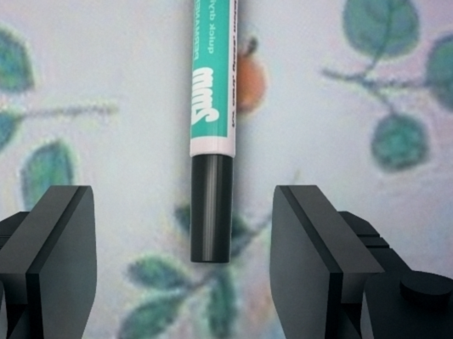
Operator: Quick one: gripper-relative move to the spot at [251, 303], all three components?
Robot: right 1.0 inches, then down 2.5 inches, then forward 3.6 inches
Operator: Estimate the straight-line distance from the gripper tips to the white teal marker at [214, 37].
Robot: 4.8 inches
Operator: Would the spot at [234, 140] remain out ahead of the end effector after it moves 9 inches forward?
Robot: no
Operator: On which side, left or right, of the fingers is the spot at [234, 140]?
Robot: right
